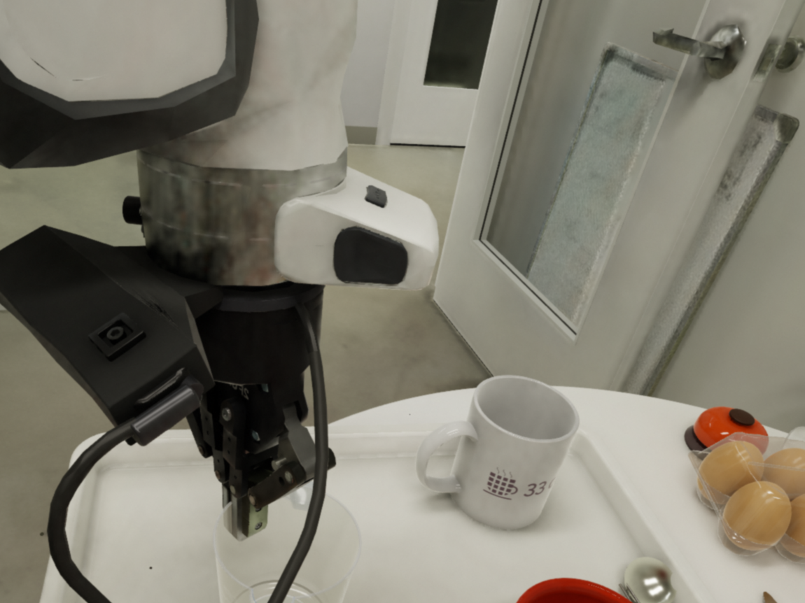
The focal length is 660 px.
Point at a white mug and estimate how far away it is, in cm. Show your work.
Pixel: (538, 436)
Opposite edges: (465, 513), (525, 377)
Span in pixels = √((525 - 465)² + (513 - 377)²) = 149 px
Actual span ≈ 12.0 cm
Depth = focal length · actual span / span in pixels = 660 · 12.0 / 149 = 53.2 cm
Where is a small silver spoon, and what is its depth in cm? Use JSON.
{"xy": [647, 587], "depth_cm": 49.3}
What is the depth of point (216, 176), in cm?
24.4
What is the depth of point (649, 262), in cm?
137.3
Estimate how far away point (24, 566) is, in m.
1.28
